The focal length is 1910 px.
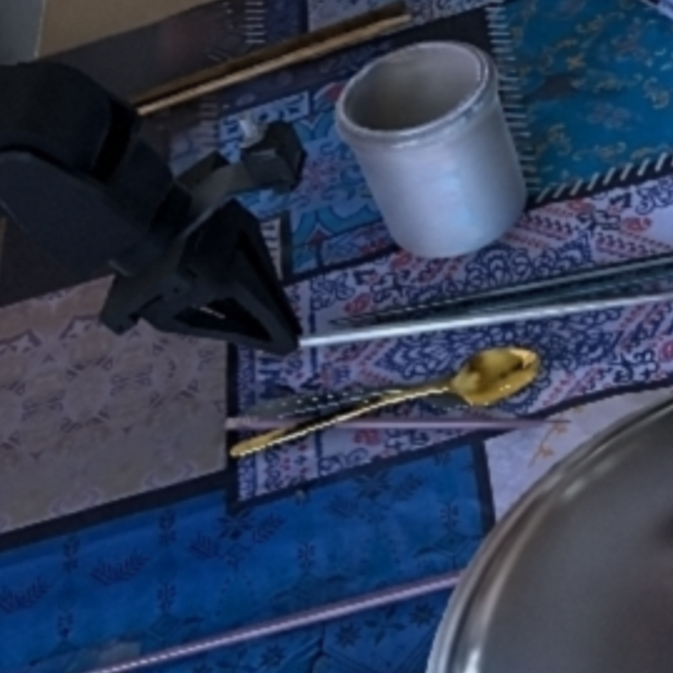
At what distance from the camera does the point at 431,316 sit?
107.6 centimetres

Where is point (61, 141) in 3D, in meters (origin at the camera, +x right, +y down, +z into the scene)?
(-0.137, -0.097, 0.969)

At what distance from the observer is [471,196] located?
1091mm

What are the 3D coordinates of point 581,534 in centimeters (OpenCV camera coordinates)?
(7.1, 5.7, 55.2)

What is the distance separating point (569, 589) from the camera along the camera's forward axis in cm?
53.7

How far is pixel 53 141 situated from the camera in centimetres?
96.5

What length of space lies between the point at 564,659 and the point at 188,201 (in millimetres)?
545

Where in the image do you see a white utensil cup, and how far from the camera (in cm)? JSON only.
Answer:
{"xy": [409, 161], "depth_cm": 107.0}

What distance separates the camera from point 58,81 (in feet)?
3.26

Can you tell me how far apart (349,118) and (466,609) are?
1.843 feet

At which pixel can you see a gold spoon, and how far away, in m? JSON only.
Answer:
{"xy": [474, 381], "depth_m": 1.022}

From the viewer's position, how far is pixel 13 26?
88.76 inches

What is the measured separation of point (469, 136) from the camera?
1068mm

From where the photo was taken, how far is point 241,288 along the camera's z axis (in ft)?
3.35
